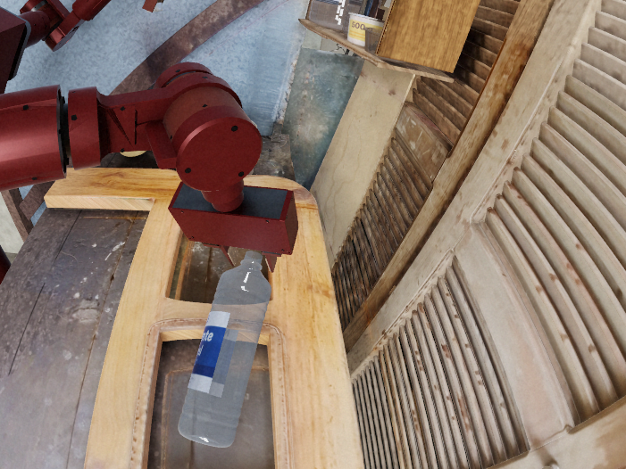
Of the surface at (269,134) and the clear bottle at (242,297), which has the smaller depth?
the clear bottle at (242,297)

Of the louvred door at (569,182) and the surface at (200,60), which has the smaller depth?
the louvred door at (569,182)

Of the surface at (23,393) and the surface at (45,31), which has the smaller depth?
the surface at (23,393)

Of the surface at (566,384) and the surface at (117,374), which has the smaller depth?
the surface at (566,384)

